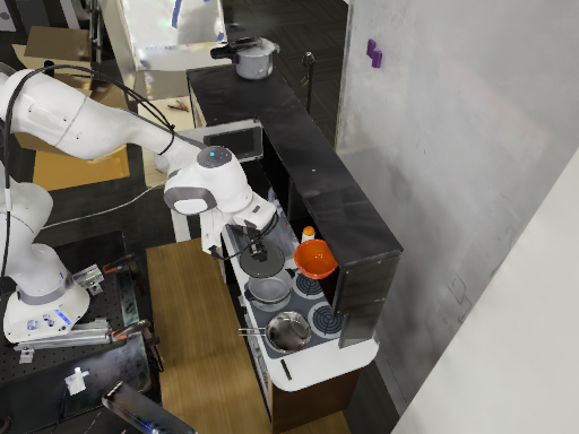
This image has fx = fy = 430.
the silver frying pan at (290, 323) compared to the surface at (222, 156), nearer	The surface at (222, 156).
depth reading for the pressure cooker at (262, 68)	134.8 cm.
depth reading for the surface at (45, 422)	107.3 cm.
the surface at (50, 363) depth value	115.9 cm.
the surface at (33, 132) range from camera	74.4 cm.
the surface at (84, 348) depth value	119.0 cm.
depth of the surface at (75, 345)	118.9 cm.
